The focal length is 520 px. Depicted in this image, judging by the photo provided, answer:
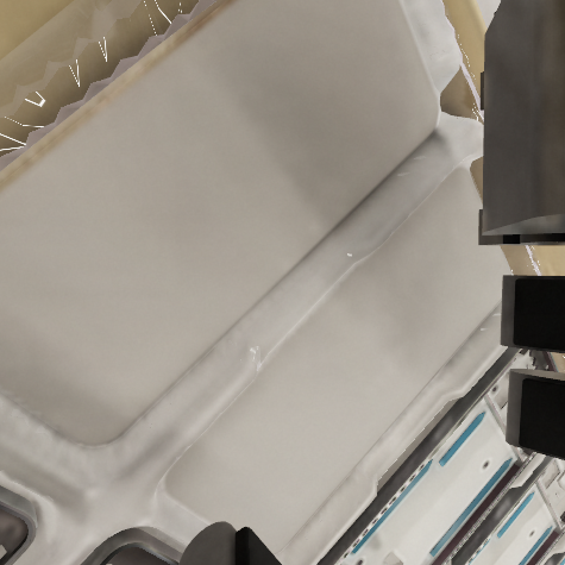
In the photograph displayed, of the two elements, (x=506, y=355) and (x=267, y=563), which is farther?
(x=506, y=355)

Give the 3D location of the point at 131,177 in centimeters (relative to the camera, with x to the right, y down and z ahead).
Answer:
(-4.1, -2.9, 14.1)

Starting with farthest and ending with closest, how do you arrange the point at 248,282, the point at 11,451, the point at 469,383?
the point at 469,383, the point at 248,282, the point at 11,451

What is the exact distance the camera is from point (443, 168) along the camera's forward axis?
0.19m

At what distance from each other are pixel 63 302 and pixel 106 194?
0.03m

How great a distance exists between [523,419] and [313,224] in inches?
3.52

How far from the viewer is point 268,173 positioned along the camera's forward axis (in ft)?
0.53

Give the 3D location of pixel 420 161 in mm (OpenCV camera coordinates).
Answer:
(51, -44, 190)

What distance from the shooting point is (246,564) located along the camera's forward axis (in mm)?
105

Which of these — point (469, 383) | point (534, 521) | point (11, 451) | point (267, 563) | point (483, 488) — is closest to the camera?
point (267, 563)

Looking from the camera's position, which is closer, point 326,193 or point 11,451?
point 11,451

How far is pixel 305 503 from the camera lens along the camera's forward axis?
0.701 feet

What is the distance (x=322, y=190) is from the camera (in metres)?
0.17

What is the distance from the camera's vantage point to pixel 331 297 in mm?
191

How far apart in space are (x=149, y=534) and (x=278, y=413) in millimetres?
61

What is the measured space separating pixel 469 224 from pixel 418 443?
105 millimetres

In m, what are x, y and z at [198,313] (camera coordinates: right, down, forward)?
(-0.027, 0.010, 0.163)

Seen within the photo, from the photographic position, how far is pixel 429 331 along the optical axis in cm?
22.3

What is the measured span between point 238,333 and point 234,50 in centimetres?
8.7

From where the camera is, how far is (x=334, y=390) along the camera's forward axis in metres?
0.20

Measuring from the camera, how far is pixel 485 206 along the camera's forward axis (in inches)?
2.31

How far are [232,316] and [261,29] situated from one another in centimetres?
8.7

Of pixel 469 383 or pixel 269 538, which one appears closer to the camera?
pixel 269 538
